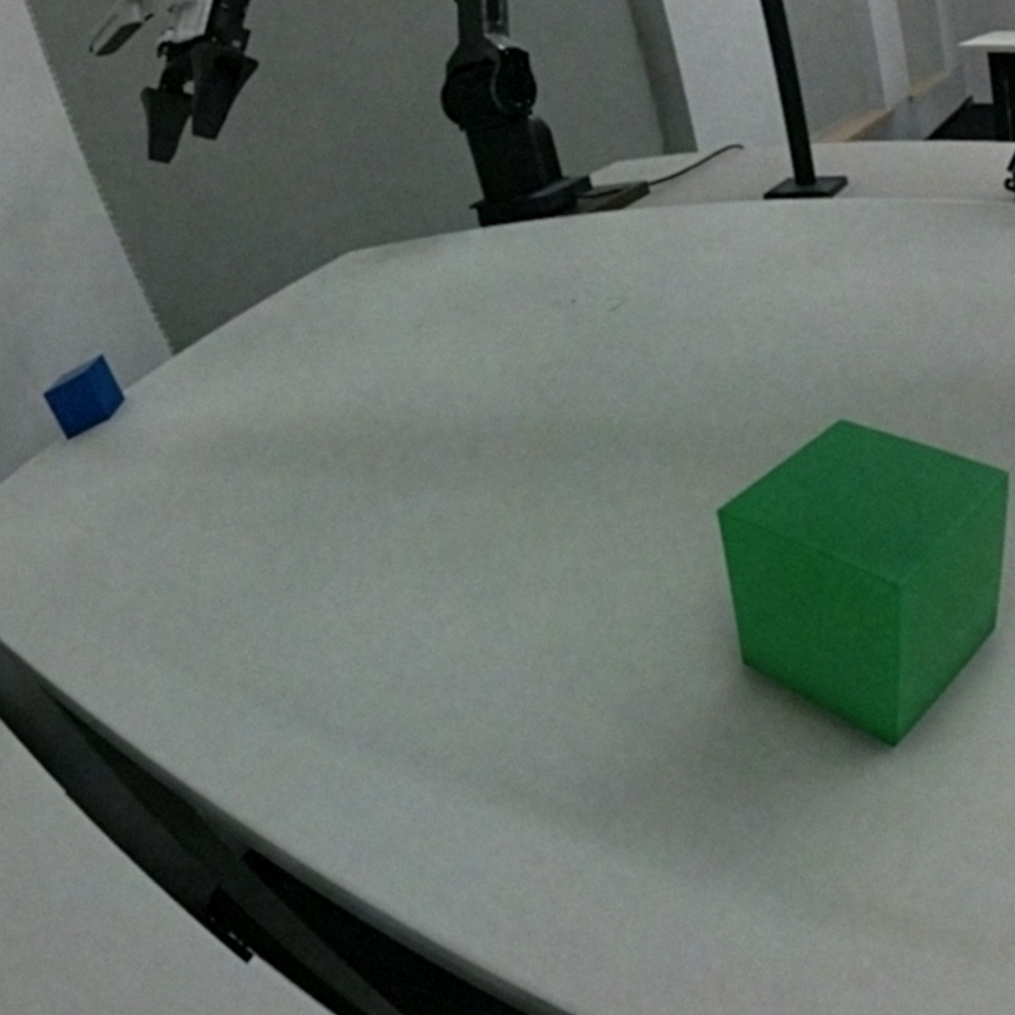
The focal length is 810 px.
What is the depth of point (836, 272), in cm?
42.5
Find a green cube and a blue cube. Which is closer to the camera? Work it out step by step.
Green cube: at (839, 564), depth ≈ 15.8 cm
Blue cube: at (73, 393), depth ≈ 59.0 cm
Comparison: 15.8 < 59.0
Closer to the camera: green cube
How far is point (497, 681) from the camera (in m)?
0.232
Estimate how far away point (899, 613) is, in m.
0.152
